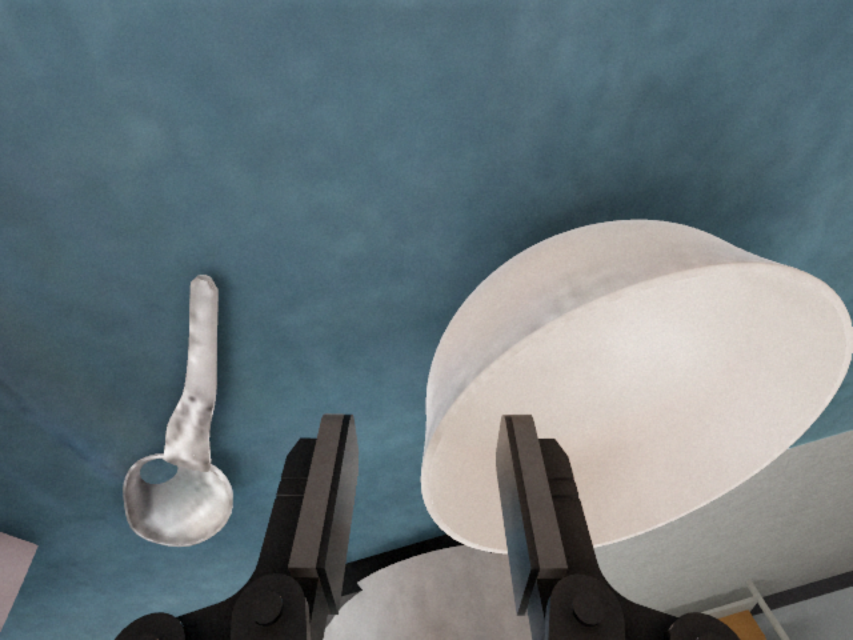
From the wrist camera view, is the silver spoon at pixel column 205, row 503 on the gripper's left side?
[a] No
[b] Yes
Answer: [b] Yes
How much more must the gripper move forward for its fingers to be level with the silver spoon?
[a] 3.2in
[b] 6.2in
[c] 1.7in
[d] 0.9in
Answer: [c] 1.7in
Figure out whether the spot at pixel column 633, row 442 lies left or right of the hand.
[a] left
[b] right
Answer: [b] right
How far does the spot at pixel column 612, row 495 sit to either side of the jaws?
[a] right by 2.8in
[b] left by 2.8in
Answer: [a] right by 2.8in
